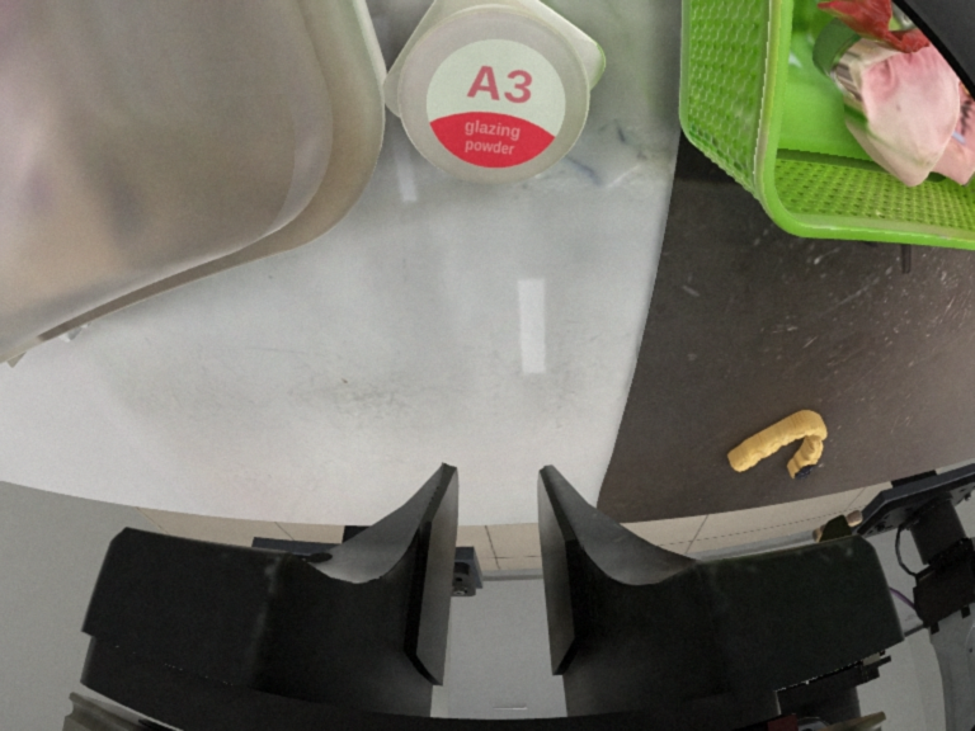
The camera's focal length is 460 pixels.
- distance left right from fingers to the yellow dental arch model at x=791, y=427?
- 6.5 inches right
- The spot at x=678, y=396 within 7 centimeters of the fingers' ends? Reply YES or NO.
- NO
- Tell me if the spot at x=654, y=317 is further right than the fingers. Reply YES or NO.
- YES
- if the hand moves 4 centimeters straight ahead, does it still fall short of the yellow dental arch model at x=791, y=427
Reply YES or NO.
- YES
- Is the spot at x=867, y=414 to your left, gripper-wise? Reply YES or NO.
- NO
